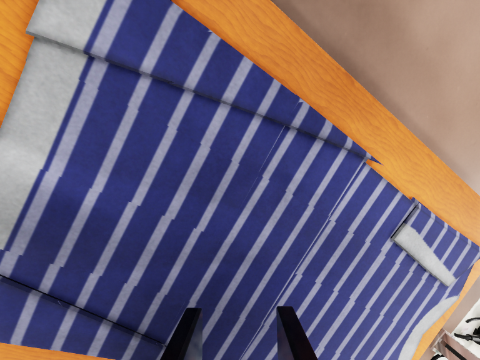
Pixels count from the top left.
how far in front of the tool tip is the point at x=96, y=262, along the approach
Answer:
6.0 centimetres
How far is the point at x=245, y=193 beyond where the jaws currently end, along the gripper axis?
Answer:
6.8 centimetres
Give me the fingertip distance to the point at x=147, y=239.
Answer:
9.9 centimetres
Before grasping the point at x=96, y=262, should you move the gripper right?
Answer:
nope
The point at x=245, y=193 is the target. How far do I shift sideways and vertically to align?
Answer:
right by 0.5 centimetres, up by 6.3 centimetres
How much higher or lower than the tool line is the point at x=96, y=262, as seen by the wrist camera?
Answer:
up by 1.0 centimetres
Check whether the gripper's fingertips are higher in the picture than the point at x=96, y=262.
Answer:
nope
